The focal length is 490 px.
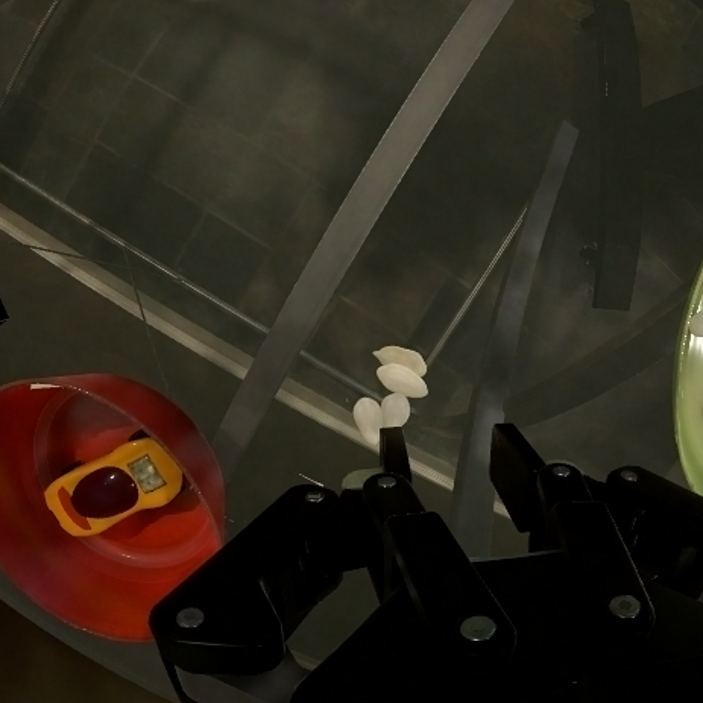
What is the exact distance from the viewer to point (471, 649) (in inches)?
2.39

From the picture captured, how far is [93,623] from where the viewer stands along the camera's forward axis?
17.6 centimetres

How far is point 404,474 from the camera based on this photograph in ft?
0.429

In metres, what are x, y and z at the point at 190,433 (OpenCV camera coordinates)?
(-0.061, 0.031, 0.179)

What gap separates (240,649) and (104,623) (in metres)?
0.162

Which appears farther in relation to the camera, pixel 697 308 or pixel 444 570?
pixel 697 308

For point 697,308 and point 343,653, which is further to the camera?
point 697,308

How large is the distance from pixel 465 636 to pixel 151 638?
0.551 ft

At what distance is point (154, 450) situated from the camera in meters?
0.185

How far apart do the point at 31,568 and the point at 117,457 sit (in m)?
0.077

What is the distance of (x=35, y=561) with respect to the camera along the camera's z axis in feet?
0.599

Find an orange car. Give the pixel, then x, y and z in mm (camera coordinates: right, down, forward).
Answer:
[122, 477], at (-94, 51, 183)

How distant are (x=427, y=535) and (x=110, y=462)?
0.487 feet

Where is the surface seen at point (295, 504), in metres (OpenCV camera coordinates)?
(-0.013, 0.036, 0.112)

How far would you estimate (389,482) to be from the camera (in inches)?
4.68

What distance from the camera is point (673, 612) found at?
6.7 centimetres

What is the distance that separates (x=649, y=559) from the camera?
4.35 inches

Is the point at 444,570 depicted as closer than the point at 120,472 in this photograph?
Yes
